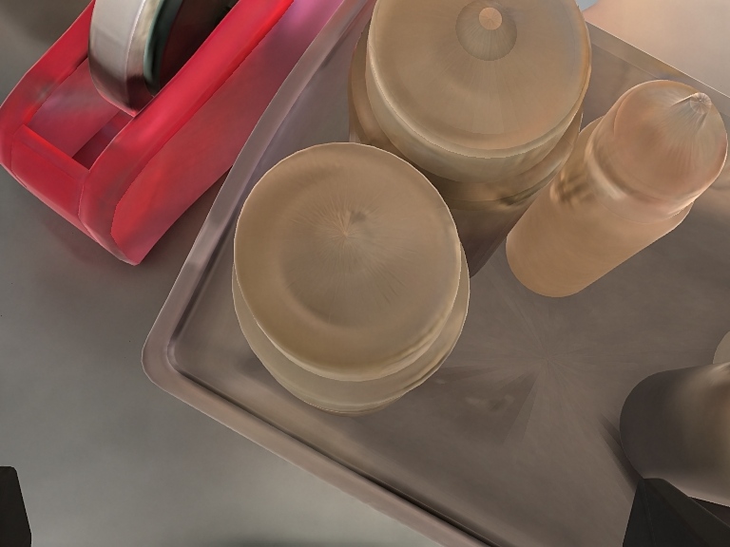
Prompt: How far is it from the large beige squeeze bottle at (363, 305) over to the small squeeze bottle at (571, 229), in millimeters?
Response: It's about 119 millimeters.

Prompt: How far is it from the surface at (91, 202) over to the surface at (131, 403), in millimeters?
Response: It's about 96 millimeters.

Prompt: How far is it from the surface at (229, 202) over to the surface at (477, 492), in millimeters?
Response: It's about 177 millimeters.

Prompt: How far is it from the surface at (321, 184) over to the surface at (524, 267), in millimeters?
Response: It's about 175 millimeters.

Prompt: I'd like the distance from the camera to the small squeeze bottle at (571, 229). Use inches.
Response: Estimated at 11 inches.

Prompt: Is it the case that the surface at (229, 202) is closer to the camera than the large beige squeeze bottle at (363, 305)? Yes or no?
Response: No.

